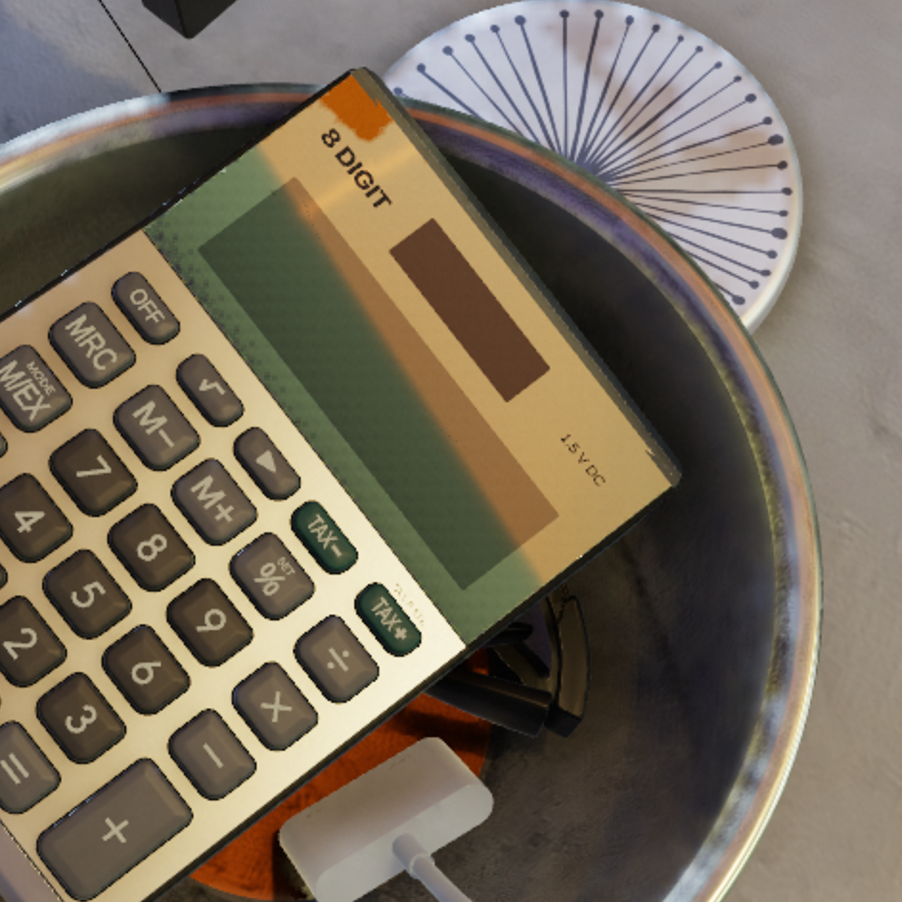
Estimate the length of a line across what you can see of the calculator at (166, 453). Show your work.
Real size ≈ 10.0 cm
Opposite edges: (39, 289), (379, 727)
Size in the image = √((379 − 39)² + (727 − 289)²) = 554 px
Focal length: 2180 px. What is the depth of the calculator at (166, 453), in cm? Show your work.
Depth = focal length × real size ÷ size in the image = 2180 × 10.0 ÷ 554 = 39.4 cm
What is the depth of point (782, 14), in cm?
51.2
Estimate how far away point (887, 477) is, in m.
0.47
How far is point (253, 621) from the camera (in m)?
0.39
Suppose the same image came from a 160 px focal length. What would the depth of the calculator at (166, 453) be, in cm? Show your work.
Depth = focal length × real size ÷ size in the image = 160 × 10.0 ÷ 554 = 2.9 cm
